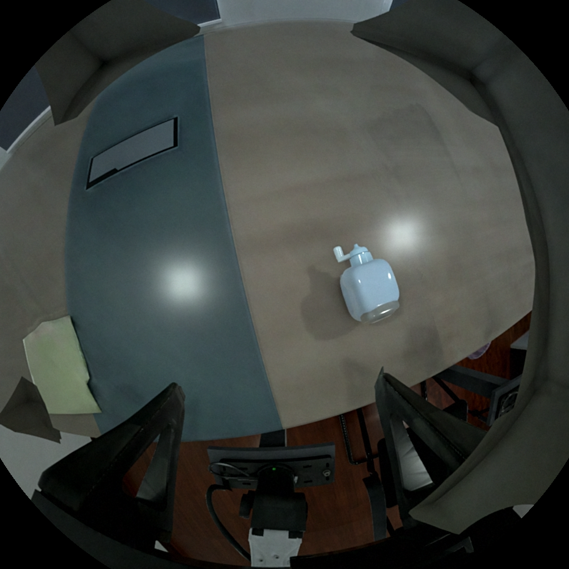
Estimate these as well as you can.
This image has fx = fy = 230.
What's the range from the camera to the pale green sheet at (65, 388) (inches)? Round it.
About 12 inches.
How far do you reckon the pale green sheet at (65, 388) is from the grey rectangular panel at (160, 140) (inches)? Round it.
Straight line: 24 inches.
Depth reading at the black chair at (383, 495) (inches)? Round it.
Approximately 16 inches.
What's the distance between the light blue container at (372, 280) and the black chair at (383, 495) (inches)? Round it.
Somewhere around 26 inches.
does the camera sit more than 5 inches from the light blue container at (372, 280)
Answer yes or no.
Yes.
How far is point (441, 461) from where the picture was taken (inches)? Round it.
Somewhere near 23 inches.
